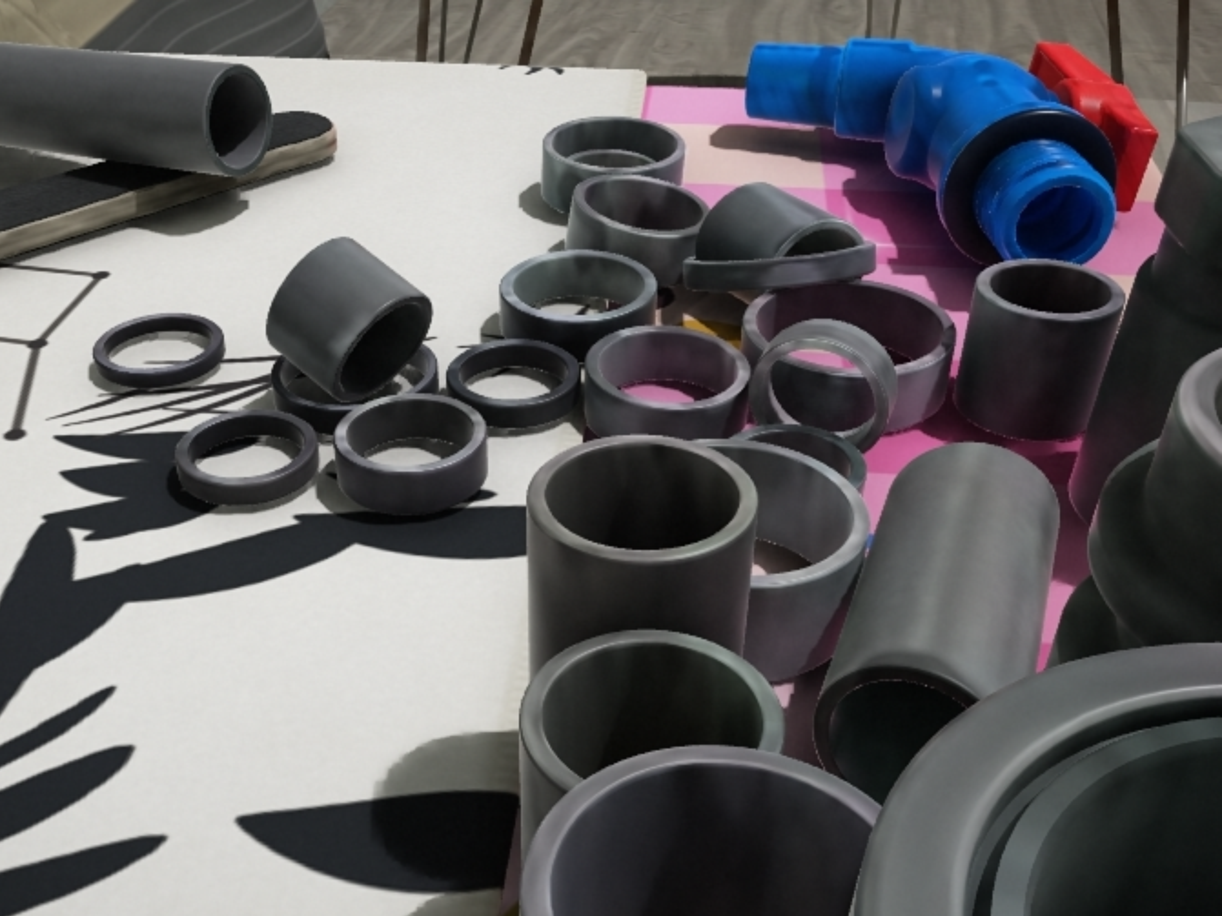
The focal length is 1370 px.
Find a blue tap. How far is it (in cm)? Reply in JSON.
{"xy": [1008, 161], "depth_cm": 24.4}
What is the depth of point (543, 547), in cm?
12.6
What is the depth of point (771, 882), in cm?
10.4
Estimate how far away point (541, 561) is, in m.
0.127
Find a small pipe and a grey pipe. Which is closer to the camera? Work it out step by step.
Small pipe: pixel (1020, 365), depth ≈ 20.5 cm
Grey pipe: pixel (184, 117), depth ≈ 26.3 cm
Comparison: 20.5 < 26.3
Answer: small pipe
